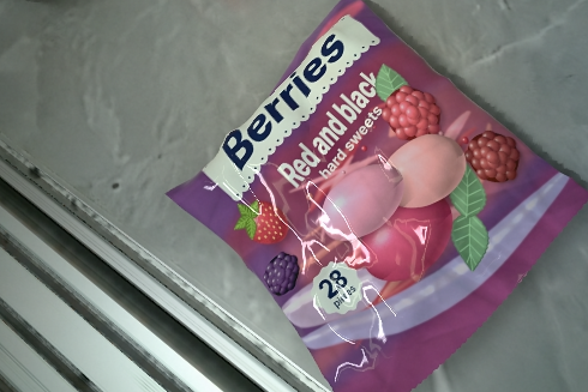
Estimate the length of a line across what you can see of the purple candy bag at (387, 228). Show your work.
Physical size ~ 13.5 cm
Edges: (256, 110), (487, 319)
Apparent size = sqrt((487 - 256)**2 + (319 - 110)**2) = 312 px
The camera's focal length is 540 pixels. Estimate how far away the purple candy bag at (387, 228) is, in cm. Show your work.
Depth = focal length * physical size / apparent size = 540 * 13.5 / 312 = 23.4 cm
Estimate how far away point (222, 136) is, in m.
0.292
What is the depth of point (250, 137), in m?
0.243
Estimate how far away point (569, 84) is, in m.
0.256
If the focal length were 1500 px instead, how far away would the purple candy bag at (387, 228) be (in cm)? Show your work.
Depth = focal length * physical size / apparent size = 1500 * 13.5 / 312 = 64.9 cm
